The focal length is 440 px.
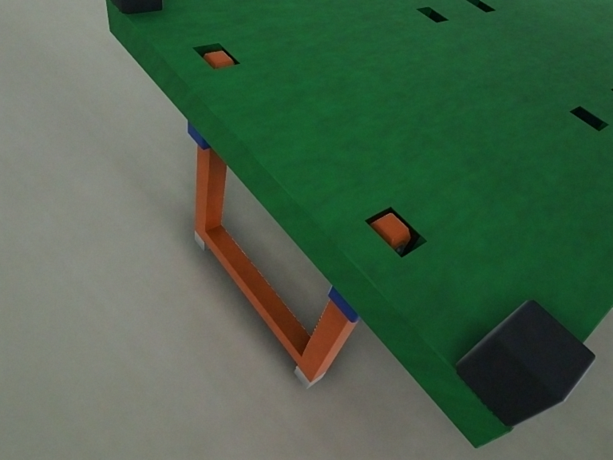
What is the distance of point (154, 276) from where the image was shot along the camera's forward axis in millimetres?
132

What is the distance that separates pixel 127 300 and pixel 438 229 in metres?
0.092

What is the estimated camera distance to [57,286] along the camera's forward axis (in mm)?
124

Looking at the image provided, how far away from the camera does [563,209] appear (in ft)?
0.283

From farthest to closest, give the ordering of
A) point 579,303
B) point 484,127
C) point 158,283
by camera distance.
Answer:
point 158,283, point 484,127, point 579,303

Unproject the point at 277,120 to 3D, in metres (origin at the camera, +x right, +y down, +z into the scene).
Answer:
(-0.006, -0.021, 0.085)

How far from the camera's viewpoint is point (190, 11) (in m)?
0.105

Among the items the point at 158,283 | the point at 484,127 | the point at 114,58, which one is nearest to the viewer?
the point at 484,127

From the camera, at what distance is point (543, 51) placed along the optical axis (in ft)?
0.448

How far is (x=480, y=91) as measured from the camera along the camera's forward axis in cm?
11.1

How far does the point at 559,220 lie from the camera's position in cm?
8.4

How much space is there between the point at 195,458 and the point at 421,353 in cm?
7.0

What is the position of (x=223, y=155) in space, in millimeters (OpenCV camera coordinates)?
(-16, -15, 86)

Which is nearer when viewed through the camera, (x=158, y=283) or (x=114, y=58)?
(x=158, y=283)

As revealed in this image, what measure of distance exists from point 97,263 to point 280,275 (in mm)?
56

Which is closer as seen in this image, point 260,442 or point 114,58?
point 260,442

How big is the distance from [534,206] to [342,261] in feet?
0.142

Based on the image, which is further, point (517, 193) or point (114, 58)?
point (114, 58)

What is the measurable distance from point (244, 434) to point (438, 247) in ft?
0.235

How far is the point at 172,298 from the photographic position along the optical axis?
0.422 ft

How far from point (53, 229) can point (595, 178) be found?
0.148 metres

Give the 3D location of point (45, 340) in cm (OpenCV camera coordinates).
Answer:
(-6.8, 2.9, 11.3)

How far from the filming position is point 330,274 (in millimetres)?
73
